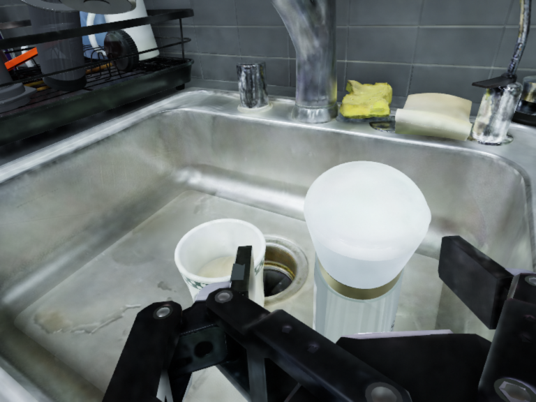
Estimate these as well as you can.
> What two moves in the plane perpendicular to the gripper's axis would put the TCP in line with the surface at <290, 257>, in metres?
In the gripper's frame, pointing the fingers straight at the surface at <290, 257> calls for a shift of 0.006 m to the left and 0.135 m down.
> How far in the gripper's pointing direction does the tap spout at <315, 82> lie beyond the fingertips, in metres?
The tap spout at <315, 82> is 0.279 m ahead.
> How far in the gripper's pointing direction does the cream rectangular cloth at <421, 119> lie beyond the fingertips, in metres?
The cream rectangular cloth at <421, 119> is 0.206 m ahead.
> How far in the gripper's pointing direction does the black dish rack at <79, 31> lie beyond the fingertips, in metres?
The black dish rack at <79, 31> is 0.311 m ahead.
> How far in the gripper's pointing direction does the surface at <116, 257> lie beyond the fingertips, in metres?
The surface at <116, 257> is 0.235 m ahead.
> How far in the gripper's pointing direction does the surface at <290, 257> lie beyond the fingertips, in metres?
The surface at <290, 257> is 0.240 m ahead.
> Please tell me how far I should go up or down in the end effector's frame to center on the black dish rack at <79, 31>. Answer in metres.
The up/down offset of the black dish rack at <79, 31> from the tool axis, in the tool frame, is 0.144 m up.
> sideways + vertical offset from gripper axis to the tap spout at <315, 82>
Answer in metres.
The alignment correction needed for the tap spout at <315, 82> in the tool frame is 0.022 m to the right and 0.084 m up.
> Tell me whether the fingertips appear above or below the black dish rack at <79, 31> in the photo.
In the photo, the fingertips are below the black dish rack at <79, 31>.
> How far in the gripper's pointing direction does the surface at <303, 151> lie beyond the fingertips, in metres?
The surface at <303, 151> is 0.295 m ahead.
